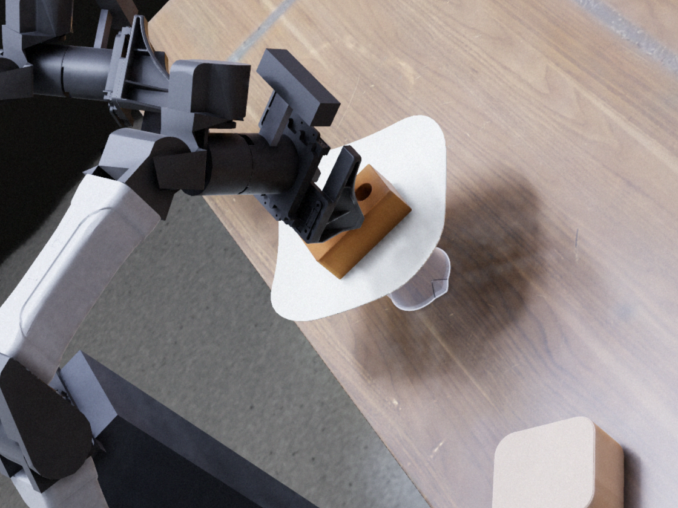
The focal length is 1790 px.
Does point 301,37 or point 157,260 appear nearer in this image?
point 301,37

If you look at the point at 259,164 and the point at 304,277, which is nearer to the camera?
the point at 259,164

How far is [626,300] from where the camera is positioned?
1.68m

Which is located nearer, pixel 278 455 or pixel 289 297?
pixel 289 297

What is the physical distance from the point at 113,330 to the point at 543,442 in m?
2.13

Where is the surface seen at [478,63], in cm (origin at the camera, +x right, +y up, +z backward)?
(15.4, 21.1, -198.3)

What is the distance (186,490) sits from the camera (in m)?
2.17

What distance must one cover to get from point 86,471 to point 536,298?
481 millimetres

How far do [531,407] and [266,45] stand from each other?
742 millimetres

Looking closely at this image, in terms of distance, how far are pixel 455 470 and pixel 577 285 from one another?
21.3cm

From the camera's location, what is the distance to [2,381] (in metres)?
1.47

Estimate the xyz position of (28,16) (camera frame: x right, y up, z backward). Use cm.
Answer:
(-33.2, 25.4, -191.6)

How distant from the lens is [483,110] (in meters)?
1.94

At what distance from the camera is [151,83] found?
74.83 inches

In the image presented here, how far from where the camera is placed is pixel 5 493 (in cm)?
356.8

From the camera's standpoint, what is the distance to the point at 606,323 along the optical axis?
168.4 cm

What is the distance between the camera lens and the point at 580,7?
75.84 inches
